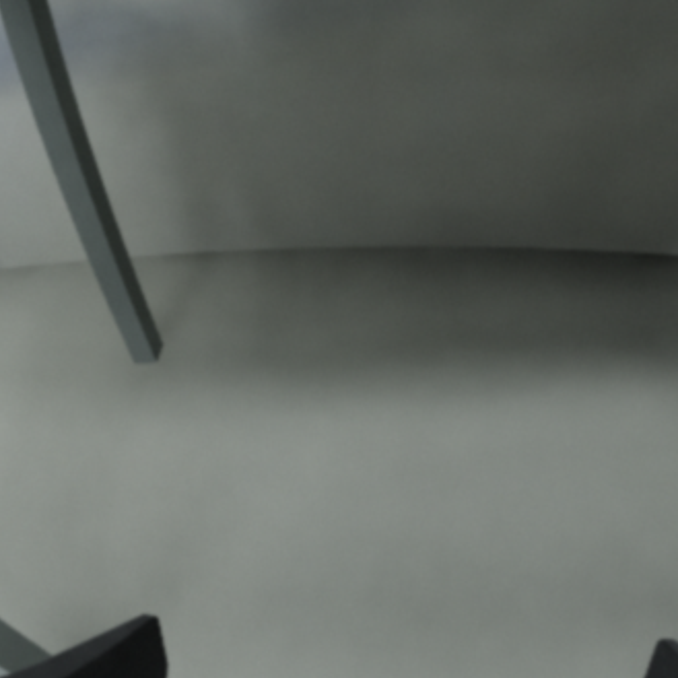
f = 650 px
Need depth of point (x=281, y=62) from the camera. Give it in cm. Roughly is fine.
~92 centimetres

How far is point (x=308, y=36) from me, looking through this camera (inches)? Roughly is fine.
~35 inches

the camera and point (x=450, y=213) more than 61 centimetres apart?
yes

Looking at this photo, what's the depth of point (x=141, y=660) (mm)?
~99 millimetres

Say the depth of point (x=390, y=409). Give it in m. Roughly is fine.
~0.90 metres

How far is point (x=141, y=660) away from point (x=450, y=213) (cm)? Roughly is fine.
~106 centimetres

